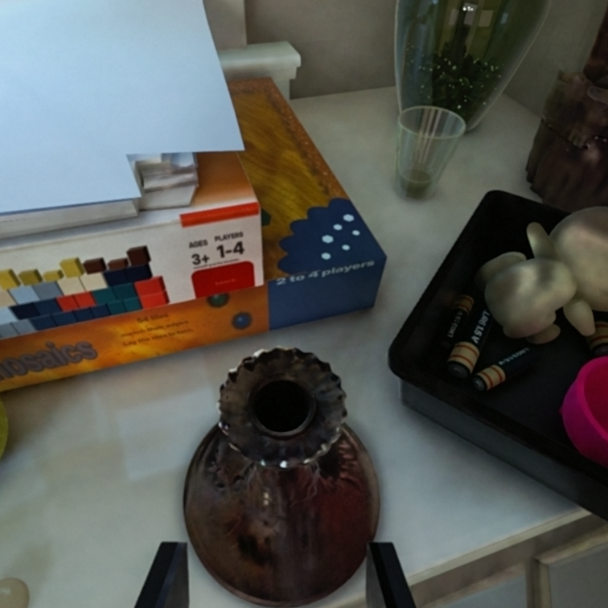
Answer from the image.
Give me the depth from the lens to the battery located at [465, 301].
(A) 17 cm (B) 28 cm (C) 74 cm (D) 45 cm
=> B
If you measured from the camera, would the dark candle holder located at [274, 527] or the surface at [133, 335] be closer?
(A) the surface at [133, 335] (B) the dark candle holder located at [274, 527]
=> B
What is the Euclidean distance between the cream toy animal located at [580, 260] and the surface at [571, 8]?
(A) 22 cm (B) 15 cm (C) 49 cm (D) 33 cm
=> D
